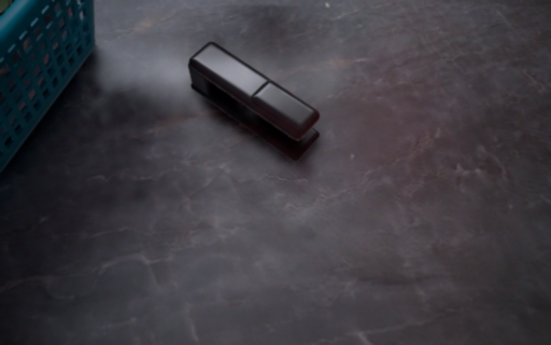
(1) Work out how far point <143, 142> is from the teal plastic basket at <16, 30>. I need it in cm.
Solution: The direct distance between point <143, 142> and the teal plastic basket at <16, 30> works out to 11.1 cm.
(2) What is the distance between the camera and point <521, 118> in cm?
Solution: The image puts point <521, 118> at a depth of 33.1 cm.
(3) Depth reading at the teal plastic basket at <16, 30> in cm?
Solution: Along the camera's viewing axis, the teal plastic basket at <16, 30> is 22.1 cm out.
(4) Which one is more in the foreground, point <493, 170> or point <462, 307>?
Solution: In the depth comparison of point <493, 170> and point <462, 307>, the closer one is point <462, 307>.
